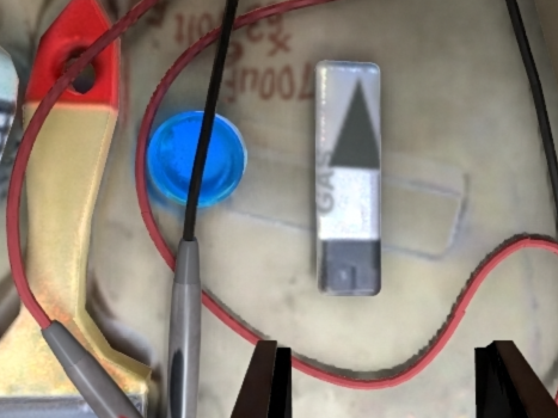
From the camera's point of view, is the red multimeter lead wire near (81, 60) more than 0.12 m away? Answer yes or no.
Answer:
yes
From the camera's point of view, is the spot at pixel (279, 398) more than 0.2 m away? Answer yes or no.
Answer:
no
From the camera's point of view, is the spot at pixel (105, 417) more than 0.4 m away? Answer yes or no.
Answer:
no
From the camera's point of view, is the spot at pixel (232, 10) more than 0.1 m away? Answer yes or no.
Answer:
yes
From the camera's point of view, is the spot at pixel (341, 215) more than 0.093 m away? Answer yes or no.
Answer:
yes
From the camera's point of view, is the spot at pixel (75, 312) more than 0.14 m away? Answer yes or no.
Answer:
yes
